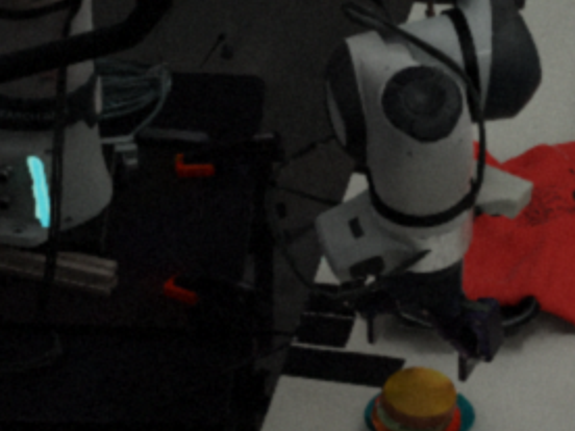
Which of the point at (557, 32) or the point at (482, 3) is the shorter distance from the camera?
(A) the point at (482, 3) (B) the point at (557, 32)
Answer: A
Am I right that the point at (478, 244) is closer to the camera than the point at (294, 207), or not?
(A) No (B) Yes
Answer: B
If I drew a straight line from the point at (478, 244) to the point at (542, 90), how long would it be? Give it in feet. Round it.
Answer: 1 foot
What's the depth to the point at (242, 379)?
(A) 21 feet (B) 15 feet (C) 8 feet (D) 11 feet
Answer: B
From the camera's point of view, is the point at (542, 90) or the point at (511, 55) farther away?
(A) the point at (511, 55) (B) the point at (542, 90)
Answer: B
